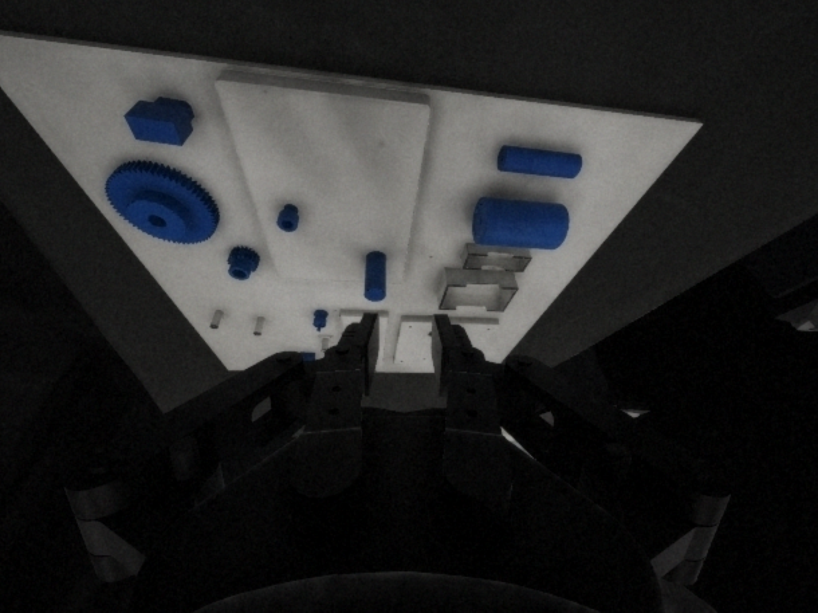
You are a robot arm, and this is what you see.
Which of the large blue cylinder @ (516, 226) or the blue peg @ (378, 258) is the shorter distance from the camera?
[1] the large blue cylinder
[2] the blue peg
1
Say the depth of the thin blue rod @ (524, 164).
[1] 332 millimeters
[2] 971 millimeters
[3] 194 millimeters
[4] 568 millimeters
3
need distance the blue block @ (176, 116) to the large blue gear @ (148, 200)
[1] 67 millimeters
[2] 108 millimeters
1
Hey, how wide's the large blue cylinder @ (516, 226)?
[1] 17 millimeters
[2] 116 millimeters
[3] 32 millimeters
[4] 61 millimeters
3
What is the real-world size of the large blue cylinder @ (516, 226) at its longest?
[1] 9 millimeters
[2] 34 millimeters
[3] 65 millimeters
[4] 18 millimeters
3
